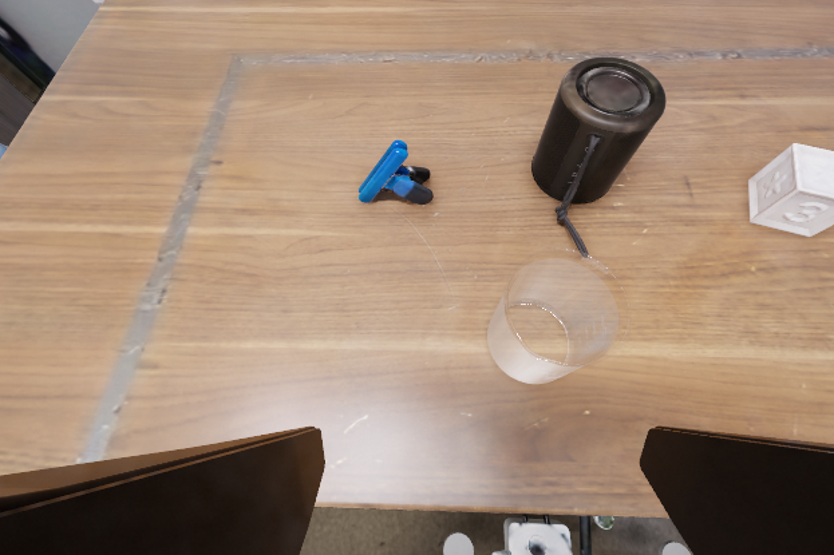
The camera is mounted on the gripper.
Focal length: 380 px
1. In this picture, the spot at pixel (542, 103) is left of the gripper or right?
Right
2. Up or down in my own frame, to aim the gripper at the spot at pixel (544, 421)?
Down
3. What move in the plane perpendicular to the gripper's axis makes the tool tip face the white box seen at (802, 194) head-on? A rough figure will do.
Right: 12 in, up: 0 in
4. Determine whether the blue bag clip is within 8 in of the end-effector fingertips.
No
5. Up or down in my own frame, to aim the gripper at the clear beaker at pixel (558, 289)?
Down
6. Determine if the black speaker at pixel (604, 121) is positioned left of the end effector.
No
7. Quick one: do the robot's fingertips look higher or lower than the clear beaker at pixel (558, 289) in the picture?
Lower
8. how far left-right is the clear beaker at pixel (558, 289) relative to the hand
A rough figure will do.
Right: 3 in
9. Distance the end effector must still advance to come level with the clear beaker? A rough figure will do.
8 in
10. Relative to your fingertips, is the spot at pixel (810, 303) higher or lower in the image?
Higher
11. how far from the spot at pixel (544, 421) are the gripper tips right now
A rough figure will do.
9 in
